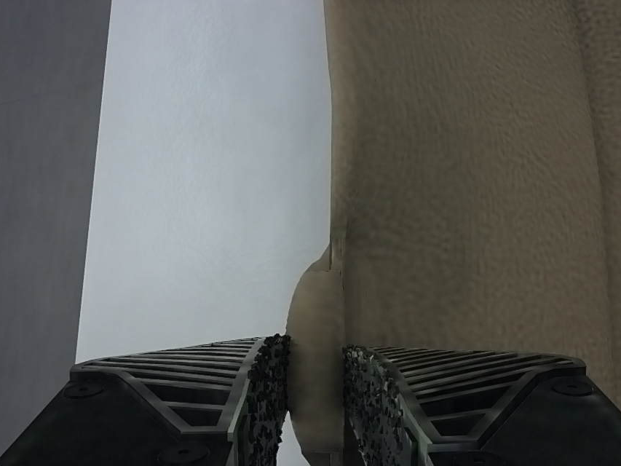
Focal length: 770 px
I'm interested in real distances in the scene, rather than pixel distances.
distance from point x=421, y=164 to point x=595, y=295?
6.9 centimeters
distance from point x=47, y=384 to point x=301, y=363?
150.1 centimeters
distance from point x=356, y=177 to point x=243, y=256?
18.2 centimeters
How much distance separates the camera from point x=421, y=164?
17.3 centimeters
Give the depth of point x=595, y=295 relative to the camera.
20.6 centimeters
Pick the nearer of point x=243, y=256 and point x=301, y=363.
Point x=301, y=363
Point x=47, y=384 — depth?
151.7 centimeters
